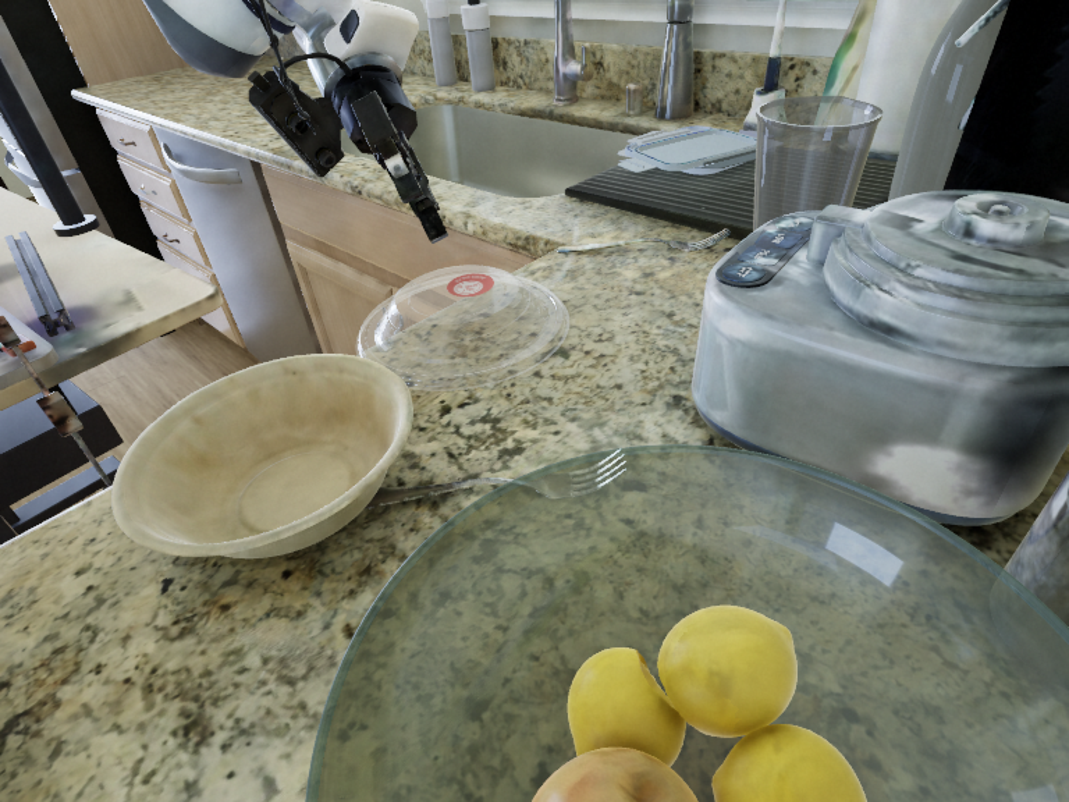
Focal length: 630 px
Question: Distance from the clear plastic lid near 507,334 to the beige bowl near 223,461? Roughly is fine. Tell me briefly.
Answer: Somewhere around 0.27 m.

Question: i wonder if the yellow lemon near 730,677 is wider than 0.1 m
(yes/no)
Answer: No.

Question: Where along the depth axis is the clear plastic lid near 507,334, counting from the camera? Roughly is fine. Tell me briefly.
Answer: Roughly 0.60 m from the viewpoint.

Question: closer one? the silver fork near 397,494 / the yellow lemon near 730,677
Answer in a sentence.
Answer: That's the yellow lemon.

